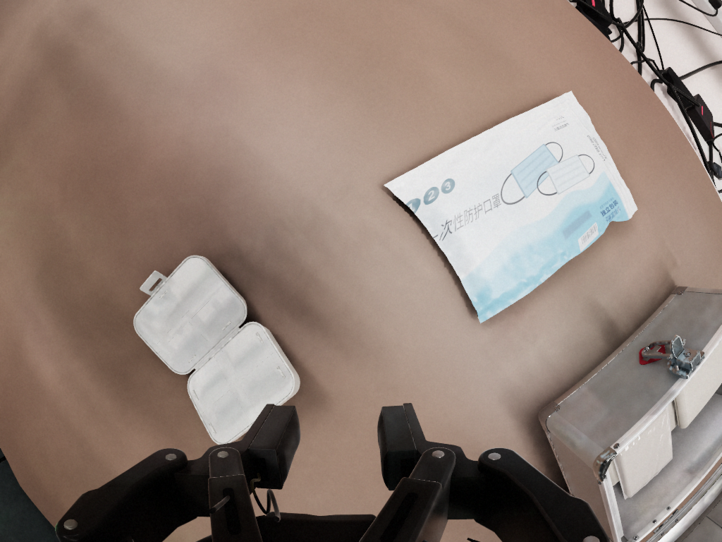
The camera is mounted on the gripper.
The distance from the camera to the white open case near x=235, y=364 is 28.1 centimetres.
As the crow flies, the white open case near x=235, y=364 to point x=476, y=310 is 21.7 centimetres.
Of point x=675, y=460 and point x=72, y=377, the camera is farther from point x=72, y=377.
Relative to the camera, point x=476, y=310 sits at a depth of 28.3 centimetres.
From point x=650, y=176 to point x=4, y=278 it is 89.2 centimetres.
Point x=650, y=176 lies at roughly 29.7 centimetres from the camera.
